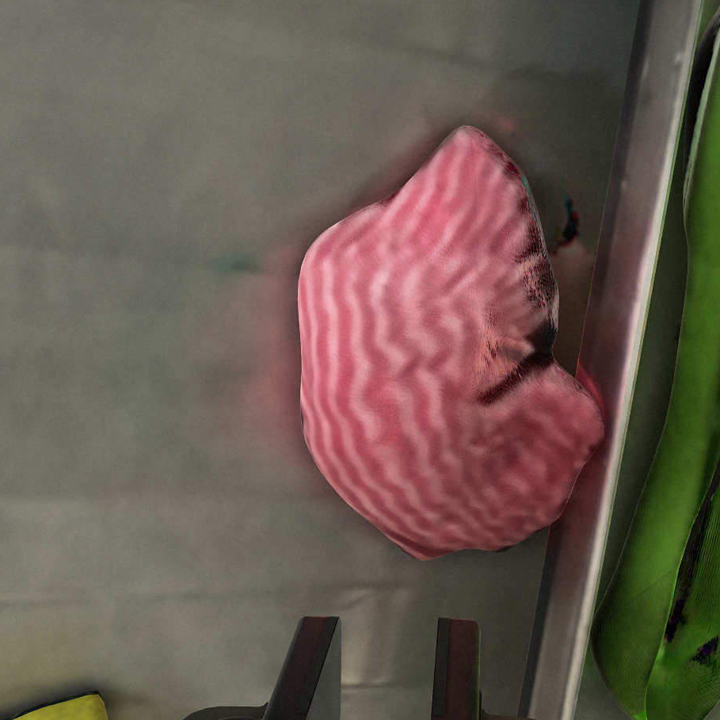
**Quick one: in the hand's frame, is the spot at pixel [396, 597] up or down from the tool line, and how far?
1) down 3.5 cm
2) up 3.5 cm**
1

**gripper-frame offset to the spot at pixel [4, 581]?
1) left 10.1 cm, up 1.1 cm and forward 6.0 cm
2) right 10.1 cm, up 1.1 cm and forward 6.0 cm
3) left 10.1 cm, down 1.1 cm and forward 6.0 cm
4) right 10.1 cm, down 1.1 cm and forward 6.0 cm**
3

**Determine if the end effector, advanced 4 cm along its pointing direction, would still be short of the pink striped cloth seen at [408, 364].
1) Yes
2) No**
1

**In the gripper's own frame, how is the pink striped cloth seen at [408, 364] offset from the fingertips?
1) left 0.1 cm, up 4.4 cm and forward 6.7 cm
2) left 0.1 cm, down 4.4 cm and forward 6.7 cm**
1

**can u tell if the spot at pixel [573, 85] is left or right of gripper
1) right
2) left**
1

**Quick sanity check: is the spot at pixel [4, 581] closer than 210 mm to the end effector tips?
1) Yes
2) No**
1

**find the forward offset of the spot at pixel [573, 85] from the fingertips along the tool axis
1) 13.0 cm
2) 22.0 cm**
1

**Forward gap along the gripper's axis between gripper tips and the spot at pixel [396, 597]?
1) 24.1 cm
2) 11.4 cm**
2

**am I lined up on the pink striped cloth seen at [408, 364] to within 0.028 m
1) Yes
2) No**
2

